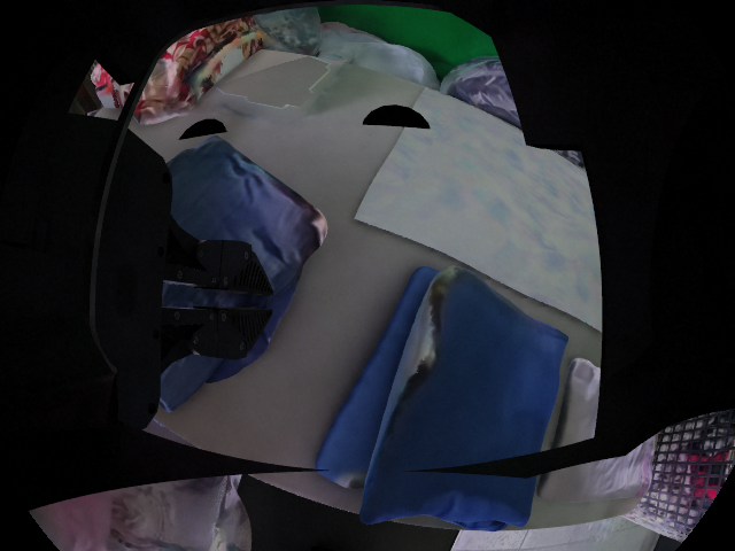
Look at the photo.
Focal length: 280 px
Judge whether pixel 408,142 lies more than 51 cm away from the camera. (yes/no)
No
Looking at this photo, what's the depth of pixel 550,374? In cm, please. Round it. Leave out the unit.
24
Could you check which is nearer to the camera, pixel 55,313 or pixel 231,303?
pixel 55,313
What's the 3D distance pixel 55,313 to pixel 231,303? In cm, please. Round it. Leave out the unit.
19
Distance from camera to pixel 248,296: does it exceed 30 cm? (yes/no)
No
Compute the norm of the vector from pixel 248,296 to pixel 156,443. In cm, please. Round it. Leave out the unit.
19
